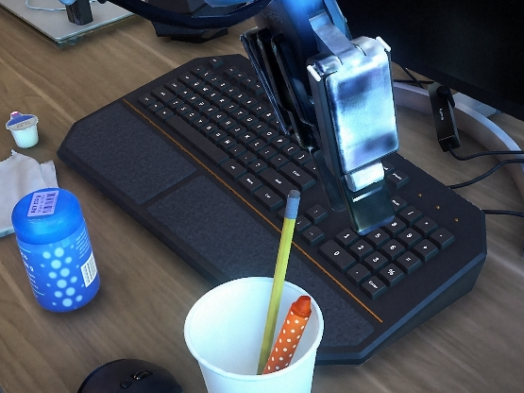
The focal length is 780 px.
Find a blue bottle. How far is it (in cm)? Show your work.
Location: (63, 236)
Edges: (38, 189), (75, 309)
Span in the image = sqrt((75 - 38)^2 + (309 - 189)^2) = 126 px
True span ≈ 10.8 cm
Depth = focal length * true span / span in the image = 780 * 10.8 / 126 = 66.9 cm
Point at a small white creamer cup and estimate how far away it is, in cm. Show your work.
Location: (19, 126)
Edges: (21, 114), (22, 148)
Span in the image = sqrt((22 - 21)^2 + (148 - 114)^2) = 34 px
True span ≈ 4.2 cm
Depth = focal length * true span / span in the image = 780 * 4.2 / 34 = 96.4 cm
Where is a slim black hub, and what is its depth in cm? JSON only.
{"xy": [441, 93], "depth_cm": 84.2}
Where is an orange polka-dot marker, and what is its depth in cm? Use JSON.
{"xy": [281, 359], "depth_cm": 51.2}
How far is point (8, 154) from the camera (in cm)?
90.6
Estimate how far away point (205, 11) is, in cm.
106.5
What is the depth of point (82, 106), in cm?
98.9
